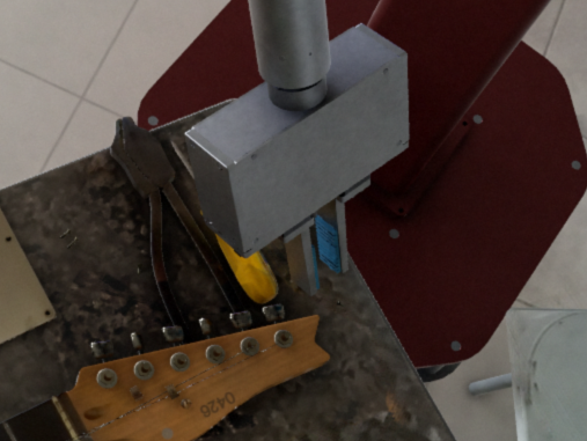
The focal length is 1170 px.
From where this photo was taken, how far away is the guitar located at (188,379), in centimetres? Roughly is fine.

81

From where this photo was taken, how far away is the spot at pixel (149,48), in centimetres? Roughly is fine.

182

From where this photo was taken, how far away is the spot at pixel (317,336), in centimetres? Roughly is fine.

88

